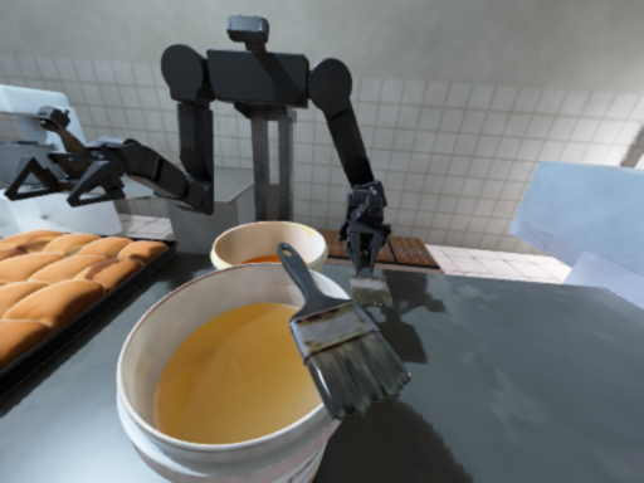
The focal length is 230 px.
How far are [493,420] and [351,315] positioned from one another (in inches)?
11.71

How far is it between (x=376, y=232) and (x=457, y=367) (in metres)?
0.262

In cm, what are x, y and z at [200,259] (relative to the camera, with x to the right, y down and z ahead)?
(-32.1, 4.8, 60.7)

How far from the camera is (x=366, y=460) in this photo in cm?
25.8

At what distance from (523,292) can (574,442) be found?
1.194 feet

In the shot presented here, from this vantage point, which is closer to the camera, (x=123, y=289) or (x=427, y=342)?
(x=427, y=342)

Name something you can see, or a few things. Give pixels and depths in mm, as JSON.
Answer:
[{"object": "grey handled pastry brush", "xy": [367, 287], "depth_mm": 375}]

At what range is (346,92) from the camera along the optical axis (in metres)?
0.617

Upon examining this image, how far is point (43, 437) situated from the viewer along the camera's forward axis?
0.258 meters

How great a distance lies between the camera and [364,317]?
0.182 m

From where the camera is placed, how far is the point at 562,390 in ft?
1.146

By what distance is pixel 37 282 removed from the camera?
0.416 meters

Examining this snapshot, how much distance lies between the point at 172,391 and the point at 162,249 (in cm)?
48.1

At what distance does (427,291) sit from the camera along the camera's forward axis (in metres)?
0.551

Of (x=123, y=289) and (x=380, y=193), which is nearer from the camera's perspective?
(x=123, y=289)

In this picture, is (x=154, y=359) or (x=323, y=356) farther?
(x=154, y=359)

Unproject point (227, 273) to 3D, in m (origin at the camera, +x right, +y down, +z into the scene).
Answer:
(-0.106, 0.036, 0.257)

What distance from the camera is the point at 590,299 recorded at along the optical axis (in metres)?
0.565
